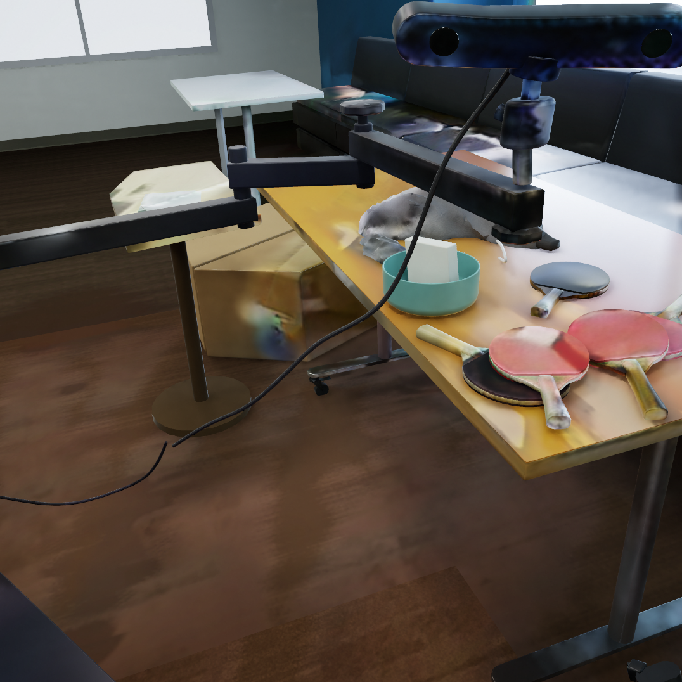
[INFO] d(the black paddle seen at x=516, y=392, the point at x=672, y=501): 117 cm
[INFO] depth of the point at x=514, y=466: 84 cm
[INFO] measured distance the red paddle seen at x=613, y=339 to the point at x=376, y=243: 59 cm
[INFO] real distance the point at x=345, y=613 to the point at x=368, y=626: 6 cm
